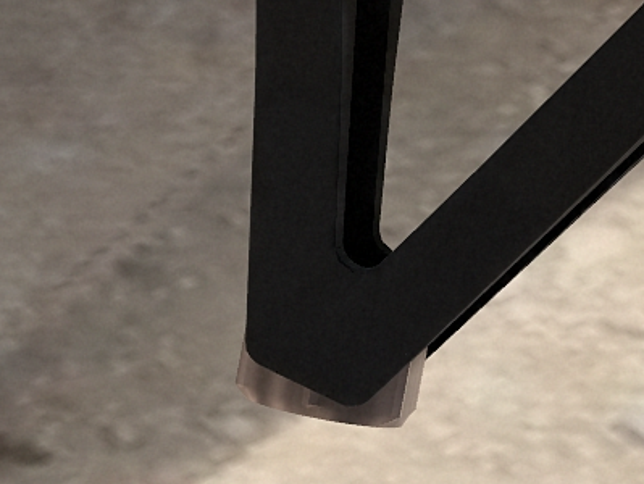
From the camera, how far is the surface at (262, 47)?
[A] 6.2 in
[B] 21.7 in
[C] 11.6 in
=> [B] 21.7 in
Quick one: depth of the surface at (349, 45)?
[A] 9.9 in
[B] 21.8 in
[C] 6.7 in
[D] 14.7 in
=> [B] 21.8 in
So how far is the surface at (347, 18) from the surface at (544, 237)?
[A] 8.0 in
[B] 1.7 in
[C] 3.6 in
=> [B] 1.7 in
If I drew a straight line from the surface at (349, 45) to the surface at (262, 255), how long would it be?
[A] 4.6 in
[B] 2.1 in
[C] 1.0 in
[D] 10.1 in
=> [C] 1.0 in
